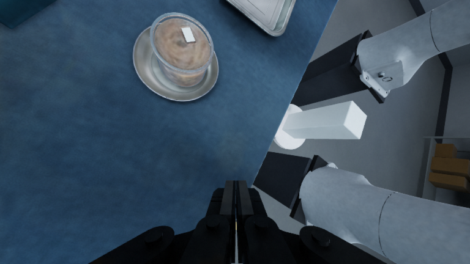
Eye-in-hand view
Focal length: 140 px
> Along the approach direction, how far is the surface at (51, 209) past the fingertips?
approximately 9.0 centimeters
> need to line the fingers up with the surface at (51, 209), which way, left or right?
left
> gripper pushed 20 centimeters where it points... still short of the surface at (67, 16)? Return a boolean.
false
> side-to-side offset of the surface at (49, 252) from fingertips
24.7 centimeters to the left
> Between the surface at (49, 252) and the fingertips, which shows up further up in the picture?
the fingertips
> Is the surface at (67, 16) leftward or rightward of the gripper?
left
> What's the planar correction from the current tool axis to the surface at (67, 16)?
24.2 centimeters to the left and 20.2 centimeters up
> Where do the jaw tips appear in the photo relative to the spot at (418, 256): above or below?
above
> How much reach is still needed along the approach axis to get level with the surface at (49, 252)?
approximately 8.4 centimeters
